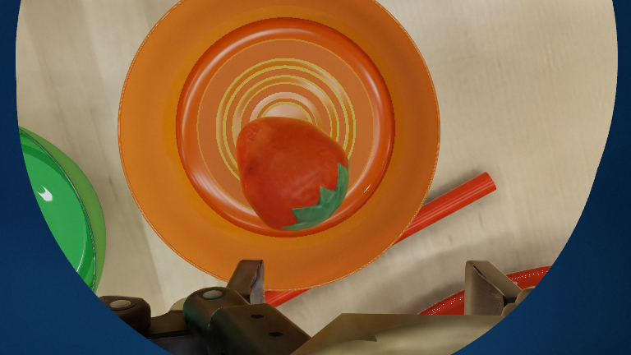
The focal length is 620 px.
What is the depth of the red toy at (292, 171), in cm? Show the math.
Actual span ~ 4.5 cm
Edges: (292, 117), (292, 231)
Span in the image = 231 - 117 = 114 px
Distance from the camera = focal length * actual span / span in the image = 620 * 4.5 / 114 = 24.5 cm
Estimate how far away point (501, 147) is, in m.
0.280
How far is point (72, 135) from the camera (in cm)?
28.1
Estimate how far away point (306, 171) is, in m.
0.234
